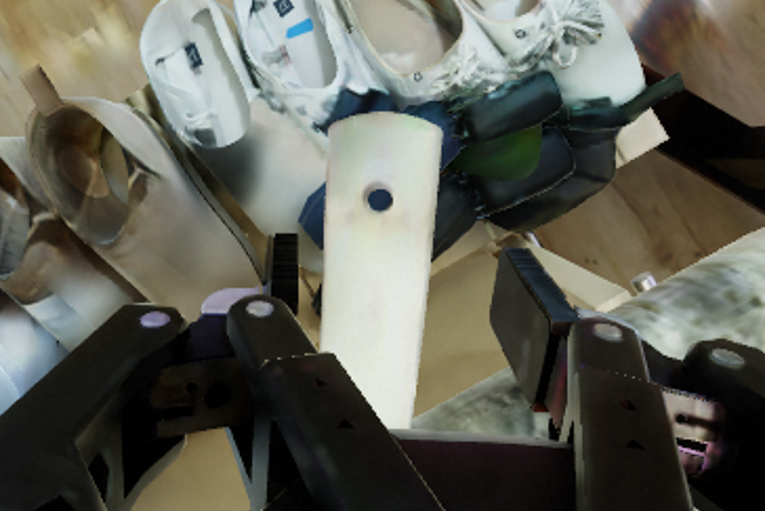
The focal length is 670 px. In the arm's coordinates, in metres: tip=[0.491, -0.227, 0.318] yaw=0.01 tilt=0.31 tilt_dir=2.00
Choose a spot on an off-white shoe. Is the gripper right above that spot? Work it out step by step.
Off-white shoe: pixel (597, 70)
Where the gripper would land: (384, 202)
Offset right in the image ~ 0.149 m
Offset up in the image ~ 0.106 m
Image right, in the arm's axes = (cos(yaw), sin(yaw)) = (cos(0.01), sin(0.01)) = (1.000, 0.010)
Image up, in the arm's axes = (-sin(yaw), cos(yaw)) = (-0.010, 1.000)
Move = offset right * image right + offset up * image up = 0.149 * (1.000, 0.010) + 0.106 * (-0.010, 1.000) = (0.148, 0.107) m
Target = tip + move = (0.491, -0.227) + (0.148, 0.107) = (0.639, -0.120) m
Length of the move = sqrt(0.148**2 + 0.107**2) = 0.183 m
Lined up (within 0.02 m)? 0.183 >= 0.02, so no
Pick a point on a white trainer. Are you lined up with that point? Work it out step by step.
White trainer: pixel (324, 62)
Where the gripper would land: (384, 202)
Offset right in the image ~ -0.056 m
Offset up in the image ~ 0.109 m
Image right, in the arm's axes = (cos(yaw), sin(yaw)) = (cos(0.01), sin(0.01)) = (1.000, 0.010)
Image up, in the arm's axes = (-sin(yaw), cos(yaw)) = (-0.010, 1.000)
Move = offset right * image right + offset up * image up = -0.056 * (1.000, 0.010) + 0.109 * (-0.010, 1.000) = (-0.057, 0.108) m
Target = tip + move = (0.491, -0.227) + (-0.057, 0.108) = (0.434, -0.119) m
Length of the move = sqrt((-0.057)**2 + 0.108**2) = 0.122 m
Lined up (within 0.02 m)? 0.122 >= 0.02, so no
